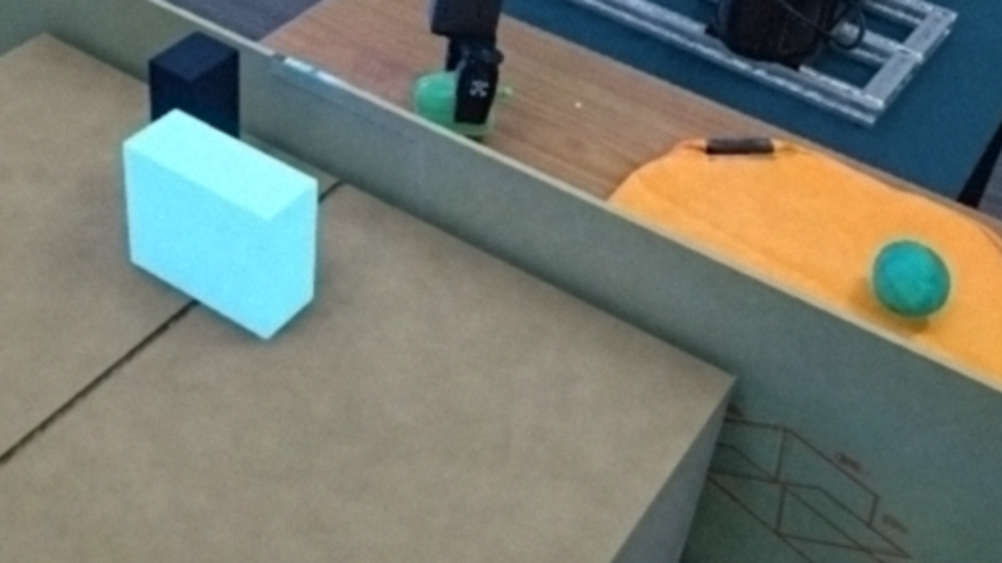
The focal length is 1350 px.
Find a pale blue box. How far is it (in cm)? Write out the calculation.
Pixel: (231, 252)
Edge pixels: (125, 174), (313, 270)
Size in pixels = sqrt((313 - 125)**2 + (270 - 174)**2) = 211 px
Actual size ~ 10.9 cm
Distance from the camera = focal length * actual size / size in pixels = 1350 * 10.9 / 211 = 69.7 cm
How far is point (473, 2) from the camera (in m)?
0.931
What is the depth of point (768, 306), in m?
0.655
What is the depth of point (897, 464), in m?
0.663
